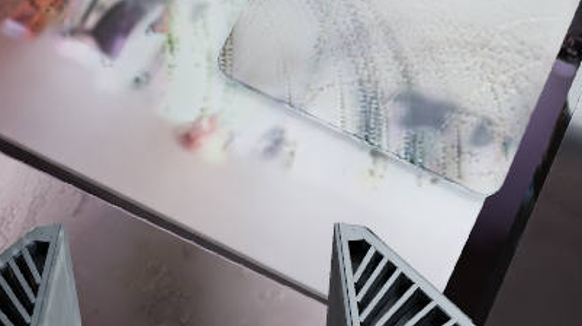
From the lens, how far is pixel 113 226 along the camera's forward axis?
471 millimetres

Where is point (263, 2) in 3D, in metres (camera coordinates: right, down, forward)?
(-0.022, -0.125, 0.646)

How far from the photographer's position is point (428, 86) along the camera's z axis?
0.64 meters

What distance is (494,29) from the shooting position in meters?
0.66

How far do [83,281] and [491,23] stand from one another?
37.8 centimetres

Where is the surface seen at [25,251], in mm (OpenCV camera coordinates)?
(-41, 14, 127)

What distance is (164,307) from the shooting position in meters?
0.47

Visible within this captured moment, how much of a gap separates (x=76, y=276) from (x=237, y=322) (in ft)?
0.31

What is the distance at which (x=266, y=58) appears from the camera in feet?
2.09

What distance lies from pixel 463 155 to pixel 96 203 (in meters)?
0.29

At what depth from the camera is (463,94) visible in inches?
25.40

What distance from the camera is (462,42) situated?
65.4cm

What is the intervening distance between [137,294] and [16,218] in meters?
0.08

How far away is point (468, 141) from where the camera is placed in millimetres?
638

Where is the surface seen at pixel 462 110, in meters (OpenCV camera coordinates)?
(0.130, -0.040, 0.642)

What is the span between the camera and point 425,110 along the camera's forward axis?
2.099ft
